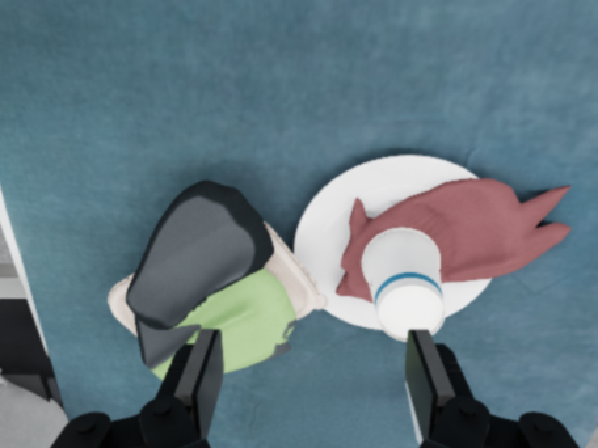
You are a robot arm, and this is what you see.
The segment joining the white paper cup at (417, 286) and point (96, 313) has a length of 14.1 inches.
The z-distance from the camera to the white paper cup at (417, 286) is 14.2 inches.
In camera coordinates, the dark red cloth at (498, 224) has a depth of 17.3 inches.
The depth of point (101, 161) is 17.4 inches.
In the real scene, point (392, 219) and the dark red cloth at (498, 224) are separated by 3.9 inches, point to point.
